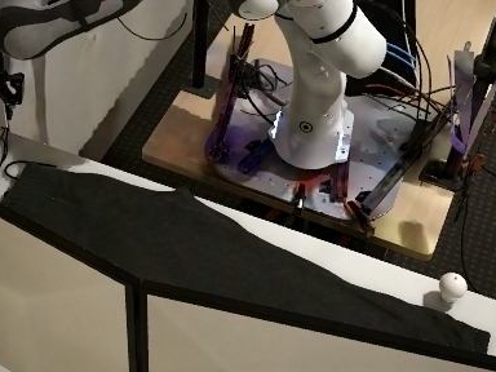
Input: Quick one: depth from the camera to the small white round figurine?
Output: 1.72 m
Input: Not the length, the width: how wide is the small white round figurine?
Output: 0.05 m
